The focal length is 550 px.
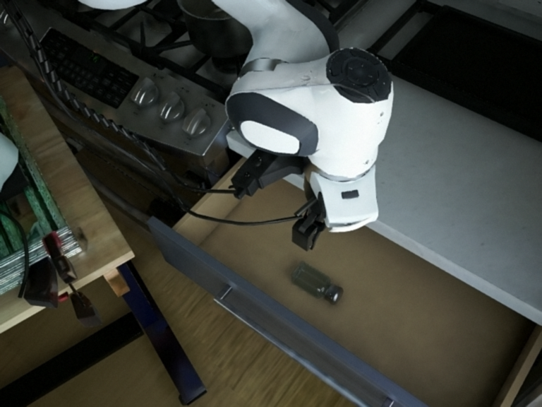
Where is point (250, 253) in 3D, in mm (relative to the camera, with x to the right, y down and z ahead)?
(-40, 100, 1098)

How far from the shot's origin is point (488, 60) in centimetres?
106.9

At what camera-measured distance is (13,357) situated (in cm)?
177.2

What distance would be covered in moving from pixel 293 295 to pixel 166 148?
0.377 metres

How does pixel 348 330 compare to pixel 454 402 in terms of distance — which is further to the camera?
pixel 348 330

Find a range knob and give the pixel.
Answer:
(195, 122)

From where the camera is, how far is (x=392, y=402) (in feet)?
2.685

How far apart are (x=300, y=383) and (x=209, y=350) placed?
30.5cm

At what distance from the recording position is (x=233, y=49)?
106.9 centimetres

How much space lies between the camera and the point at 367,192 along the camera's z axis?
2.125ft

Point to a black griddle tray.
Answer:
(497,91)

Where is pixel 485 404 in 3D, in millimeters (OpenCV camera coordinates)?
(355, 333, 906)

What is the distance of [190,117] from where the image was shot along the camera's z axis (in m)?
1.013

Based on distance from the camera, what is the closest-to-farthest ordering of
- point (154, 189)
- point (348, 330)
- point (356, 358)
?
1. point (356, 358)
2. point (348, 330)
3. point (154, 189)

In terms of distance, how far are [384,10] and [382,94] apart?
75.8 centimetres

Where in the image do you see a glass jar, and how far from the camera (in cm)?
[320,285], 100.4 cm

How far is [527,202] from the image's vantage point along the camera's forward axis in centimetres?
91.1

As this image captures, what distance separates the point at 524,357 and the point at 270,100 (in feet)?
2.028

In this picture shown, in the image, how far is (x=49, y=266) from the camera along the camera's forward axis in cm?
88.5
